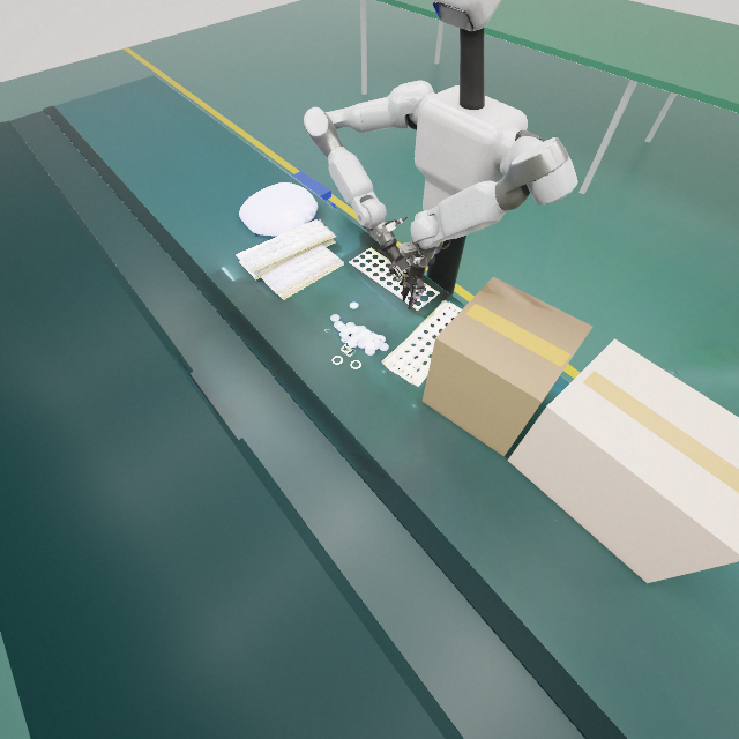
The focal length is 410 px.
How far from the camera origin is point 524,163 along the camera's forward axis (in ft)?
2.748

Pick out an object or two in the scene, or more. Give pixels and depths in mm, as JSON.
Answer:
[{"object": "white perforated sheet", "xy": [390, 358], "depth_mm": 1295}, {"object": "brown cardboard box", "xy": [479, 385], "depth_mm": 974}]

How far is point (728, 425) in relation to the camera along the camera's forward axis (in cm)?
83.5

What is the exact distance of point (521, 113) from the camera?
116.3 centimetres

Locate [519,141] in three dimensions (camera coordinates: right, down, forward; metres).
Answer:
(0.398, -0.607, 1.079)

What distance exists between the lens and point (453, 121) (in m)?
1.173

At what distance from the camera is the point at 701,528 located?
72.7 centimetres

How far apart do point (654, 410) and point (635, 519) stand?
0.230 meters

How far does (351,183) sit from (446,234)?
49.5cm

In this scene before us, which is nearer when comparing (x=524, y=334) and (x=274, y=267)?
(x=524, y=334)

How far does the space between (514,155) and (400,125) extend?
0.472 meters

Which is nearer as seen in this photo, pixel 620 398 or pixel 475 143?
pixel 620 398

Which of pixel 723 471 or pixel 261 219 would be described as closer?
pixel 723 471

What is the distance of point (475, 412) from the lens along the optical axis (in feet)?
3.499

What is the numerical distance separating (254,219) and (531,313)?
117.0 cm

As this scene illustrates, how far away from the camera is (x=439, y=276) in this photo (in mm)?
1665

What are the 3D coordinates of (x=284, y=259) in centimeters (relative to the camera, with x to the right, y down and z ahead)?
(-32.2, -41.9, 154.0)

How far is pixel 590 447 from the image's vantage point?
2.720ft
